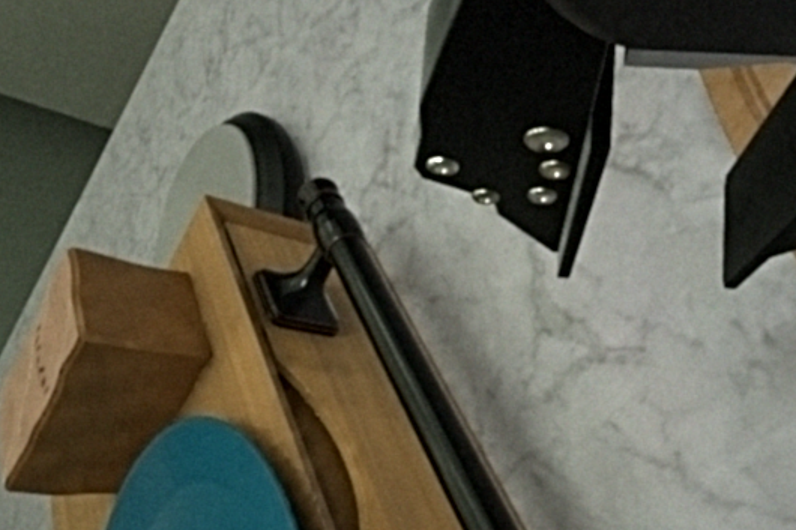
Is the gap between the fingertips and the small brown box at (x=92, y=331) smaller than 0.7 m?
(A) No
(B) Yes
(B) Yes
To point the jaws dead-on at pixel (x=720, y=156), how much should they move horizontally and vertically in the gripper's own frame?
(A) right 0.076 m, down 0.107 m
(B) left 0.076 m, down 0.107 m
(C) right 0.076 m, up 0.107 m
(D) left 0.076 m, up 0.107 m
(C) right 0.076 m, up 0.107 m
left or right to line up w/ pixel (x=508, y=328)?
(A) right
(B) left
(B) left
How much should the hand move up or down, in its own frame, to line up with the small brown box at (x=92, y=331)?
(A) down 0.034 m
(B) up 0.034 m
(B) up 0.034 m
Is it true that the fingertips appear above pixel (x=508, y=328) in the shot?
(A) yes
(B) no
(A) yes
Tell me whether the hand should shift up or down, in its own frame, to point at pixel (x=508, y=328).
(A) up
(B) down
(A) up
